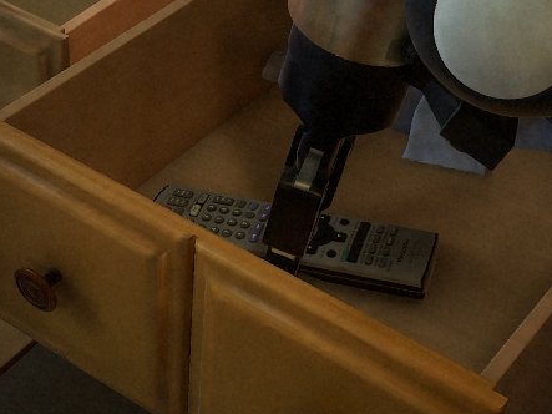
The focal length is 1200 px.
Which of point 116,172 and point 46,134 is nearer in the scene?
point 46,134

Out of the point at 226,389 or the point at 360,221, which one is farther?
the point at 360,221

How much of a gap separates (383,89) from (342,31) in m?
0.048

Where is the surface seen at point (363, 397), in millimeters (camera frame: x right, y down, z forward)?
(43, 93, 588)

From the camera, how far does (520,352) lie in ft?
1.943

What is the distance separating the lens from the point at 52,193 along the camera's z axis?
65.5 cm

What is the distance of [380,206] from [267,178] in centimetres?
8.4

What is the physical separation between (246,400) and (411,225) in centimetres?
24.7

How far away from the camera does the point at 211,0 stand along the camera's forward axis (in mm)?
836

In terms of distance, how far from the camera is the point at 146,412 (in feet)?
4.733

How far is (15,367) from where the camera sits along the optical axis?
148.2 centimetres

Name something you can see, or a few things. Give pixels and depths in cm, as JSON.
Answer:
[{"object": "remote control", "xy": [349, 250], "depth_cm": 78.2}]

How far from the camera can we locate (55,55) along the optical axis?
758 mm

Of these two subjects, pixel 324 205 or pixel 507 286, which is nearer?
pixel 324 205

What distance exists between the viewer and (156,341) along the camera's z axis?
67.1cm

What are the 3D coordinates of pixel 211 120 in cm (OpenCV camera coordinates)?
(-4.9, -6.5, 90.3)

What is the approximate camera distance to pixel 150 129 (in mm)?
837

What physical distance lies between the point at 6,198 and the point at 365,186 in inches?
11.54
